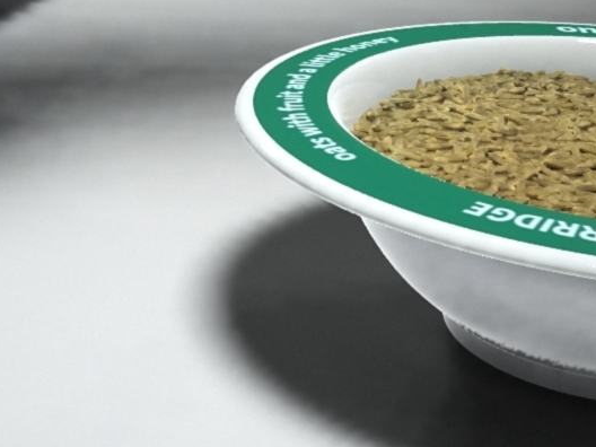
The green-rimmed bowl near x=568, y=278 to the spot at pixel x=388, y=400, how far? Measure in meters. Roughly is fine. 0.05 m
Which is further into the scene, the spot at pixel x=193, y=229 or the green-rimmed bowl near x=568, y=278? the spot at pixel x=193, y=229
Determine whether the spot at pixel x=472, y=410 is located at a distance greater than 0.12 m from the camera. True or false? true
Is the spot at pixel x=388, y=400 further back in the scene than the spot at pixel x=93, y=242? True or false? false
